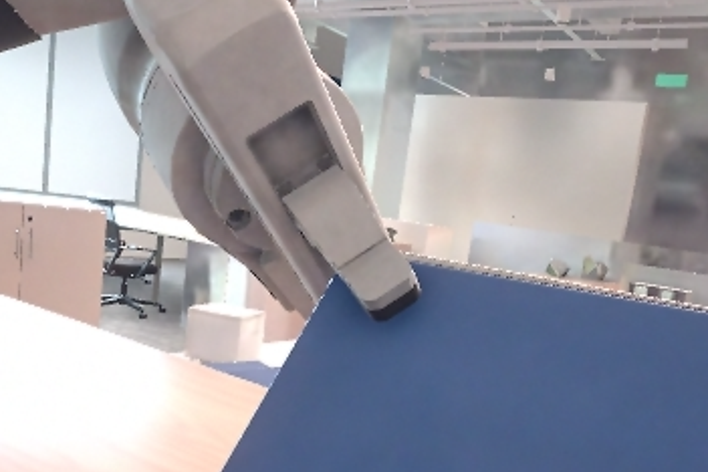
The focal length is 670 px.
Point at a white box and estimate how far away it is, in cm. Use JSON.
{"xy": [230, 331], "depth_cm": 154.9}
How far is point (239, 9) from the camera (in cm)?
17.3
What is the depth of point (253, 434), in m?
0.192
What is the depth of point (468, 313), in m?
0.197
